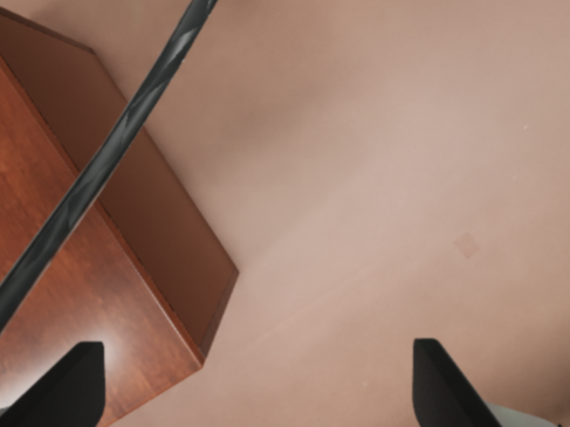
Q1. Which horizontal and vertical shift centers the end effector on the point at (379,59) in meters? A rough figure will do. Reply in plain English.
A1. Needs 0.12 meters to the right and 0.17 meters up to point at the point at (379,59).

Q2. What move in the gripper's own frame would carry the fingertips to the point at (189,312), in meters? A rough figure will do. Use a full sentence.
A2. The gripper should go 0.08 meters to the left, 0.08 meters down and 0.20 meters forward.

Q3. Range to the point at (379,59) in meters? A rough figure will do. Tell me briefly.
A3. Estimated at 0.48 meters.

